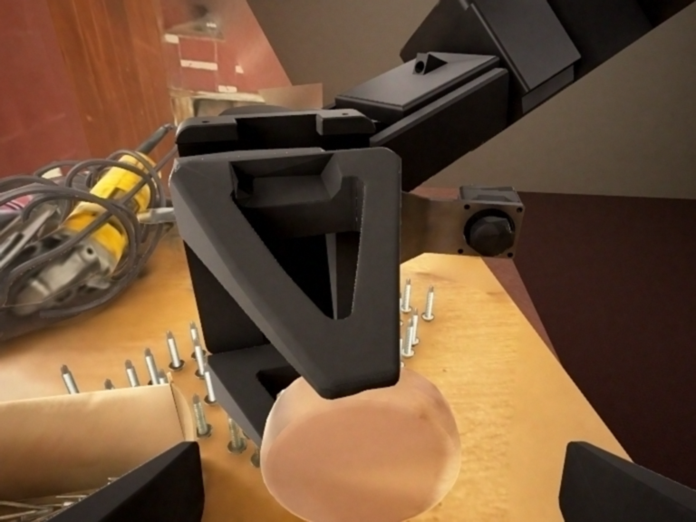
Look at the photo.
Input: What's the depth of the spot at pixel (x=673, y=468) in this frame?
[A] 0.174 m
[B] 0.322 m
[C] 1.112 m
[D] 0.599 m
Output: C
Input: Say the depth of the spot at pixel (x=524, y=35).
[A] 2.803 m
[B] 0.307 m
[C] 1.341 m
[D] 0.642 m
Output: B
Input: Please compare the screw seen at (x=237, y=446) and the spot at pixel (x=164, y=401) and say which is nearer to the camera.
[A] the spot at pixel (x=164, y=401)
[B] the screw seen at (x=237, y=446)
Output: A
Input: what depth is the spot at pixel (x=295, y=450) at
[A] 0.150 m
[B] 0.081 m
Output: B
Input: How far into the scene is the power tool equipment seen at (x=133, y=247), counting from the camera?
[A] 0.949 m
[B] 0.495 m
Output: B
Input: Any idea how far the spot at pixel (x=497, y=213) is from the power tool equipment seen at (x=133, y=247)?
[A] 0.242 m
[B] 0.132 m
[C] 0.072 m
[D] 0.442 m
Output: D
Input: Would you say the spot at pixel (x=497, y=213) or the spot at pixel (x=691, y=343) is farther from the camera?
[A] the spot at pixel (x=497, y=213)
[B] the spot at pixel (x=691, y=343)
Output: B
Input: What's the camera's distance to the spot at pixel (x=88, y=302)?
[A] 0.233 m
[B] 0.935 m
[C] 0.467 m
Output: C
